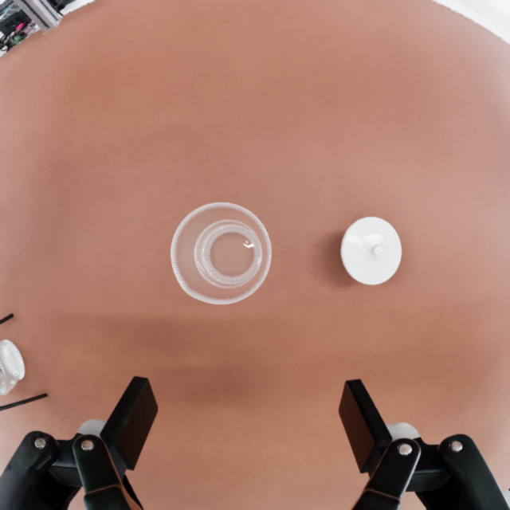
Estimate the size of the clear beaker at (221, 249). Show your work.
Real size ≈ 5.8 cm
Edge pixels: (221, 202), (221, 304)
Apparent size = 304 - 202 = 102 px
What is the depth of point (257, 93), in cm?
21.4
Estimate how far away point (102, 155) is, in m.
0.215
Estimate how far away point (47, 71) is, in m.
0.218
